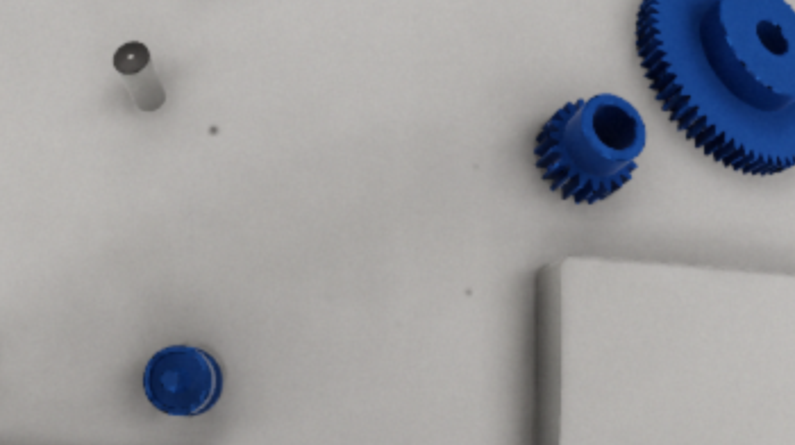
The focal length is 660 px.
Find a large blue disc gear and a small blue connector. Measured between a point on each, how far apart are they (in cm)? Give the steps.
Large blue disc gear: pixel (718, 42), depth: about 13.0 cm
Small blue connector: pixel (173, 378), depth: about 11.2 cm
Offset in the image plane: about 14.5 cm
Depth offset = 13.0 - 11.2 = 1.8 cm
Total distance = sqrt(offset in the image plane^2 + depth offset^2) = sqrt(14.5^2 + 1.8^2) = 14.6 cm
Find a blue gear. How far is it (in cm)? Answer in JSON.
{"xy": [566, 141], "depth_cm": 13.0}
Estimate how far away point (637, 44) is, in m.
0.146
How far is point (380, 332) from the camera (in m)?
0.136
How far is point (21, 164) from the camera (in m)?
0.139
